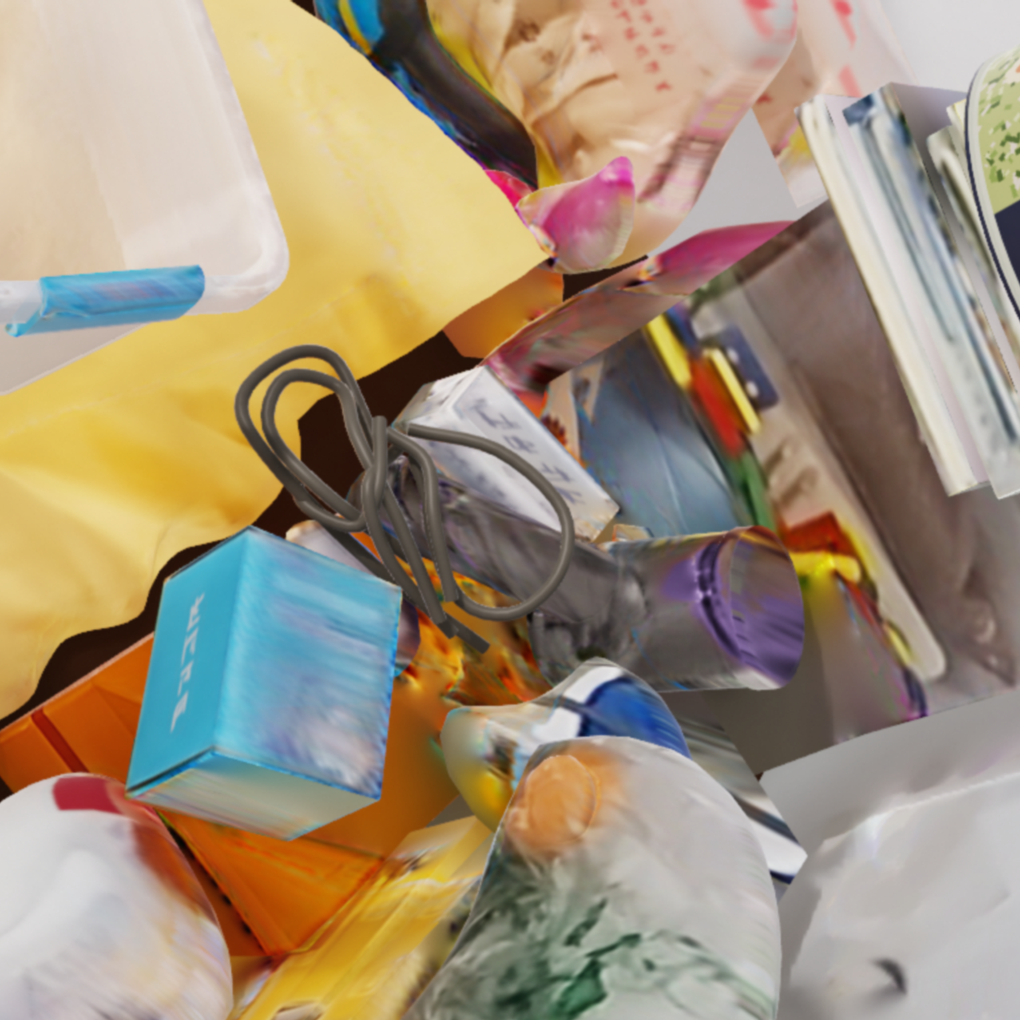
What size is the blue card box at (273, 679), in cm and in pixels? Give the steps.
Physical size: about 11.3 cm
Endpoints: (245, 831), (299, 545)
Size in pixels = sqrt((299 - 245)^2 + (831 - 545)^2) = 291 px
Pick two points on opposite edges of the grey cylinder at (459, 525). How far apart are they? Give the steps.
Physical size: about 28.6 cm
Endpoints: (246, 438), (799, 664)
Size in pixels = sqrt((799 - 246)^2 + (664 - 438)^2) = 597 px
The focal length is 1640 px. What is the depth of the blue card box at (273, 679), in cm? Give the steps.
Distance from the camera = focal length * physical size / size in pixels = 1640 * 11.3 / 291 = 63.7 cm
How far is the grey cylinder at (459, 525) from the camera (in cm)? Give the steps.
Distance from the camera = focal length * physical size / size in pixels = 1640 * 28.6 / 597 = 78.6 cm
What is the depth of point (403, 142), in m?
0.885
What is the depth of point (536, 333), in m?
0.918
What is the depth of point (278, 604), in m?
0.629
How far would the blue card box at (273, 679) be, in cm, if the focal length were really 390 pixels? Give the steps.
Distance from the camera = focal length * physical size / size in pixels = 390 * 11.3 / 291 = 15.1 cm
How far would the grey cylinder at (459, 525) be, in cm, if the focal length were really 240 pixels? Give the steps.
Distance from the camera = focal length * physical size / size in pixels = 240 * 28.6 / 597 = 11.5 cm
